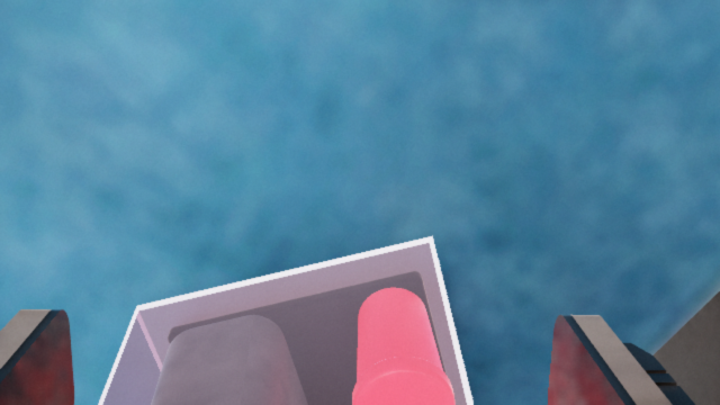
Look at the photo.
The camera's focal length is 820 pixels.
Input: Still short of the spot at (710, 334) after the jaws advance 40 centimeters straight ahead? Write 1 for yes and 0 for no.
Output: 0
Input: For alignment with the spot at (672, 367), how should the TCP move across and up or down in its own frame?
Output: Aligning the claw with the spot at (672, 367) in gripper coordinates takes 17.0 centimeters to the right and 11.7 centimeters down.
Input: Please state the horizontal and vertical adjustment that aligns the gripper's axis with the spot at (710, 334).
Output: In the gripper's frame, pointing the fingers straight at the spot at (710, 334) calls for a shift of 18.4 centimeters to the right and 9.8 centimeters down.
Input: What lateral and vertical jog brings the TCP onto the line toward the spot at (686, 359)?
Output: Move 17.5 centimeters to the right and 11.1 centimeters down.
